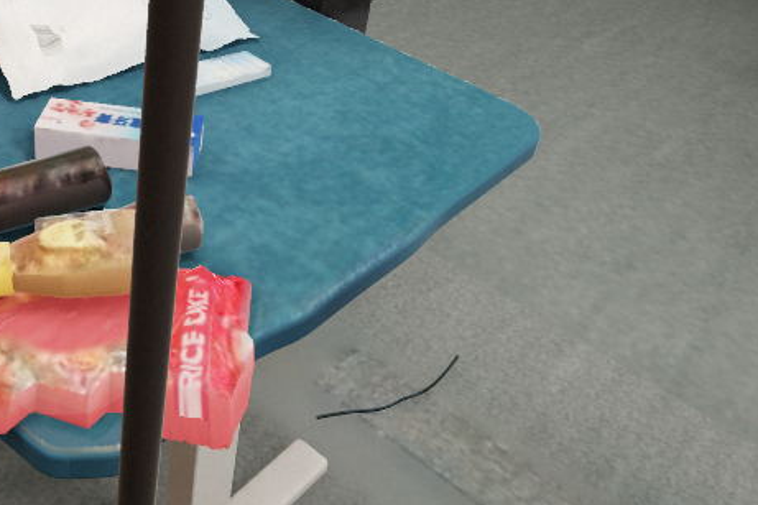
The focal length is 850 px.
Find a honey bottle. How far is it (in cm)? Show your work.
Location: (81, 252)
Endpoints: (71, 220), (75, 297)
Size in pixels = √((75 − 71)² + (297 − 220)²) = 77 px
Actual size ≈ 5.9 cm
Distance = focal length × actual size / size in pixels = 850 × 5.9 / 77 = 65.1 cm
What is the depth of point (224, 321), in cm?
63.8
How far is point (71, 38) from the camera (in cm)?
95.3
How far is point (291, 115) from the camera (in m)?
0.96
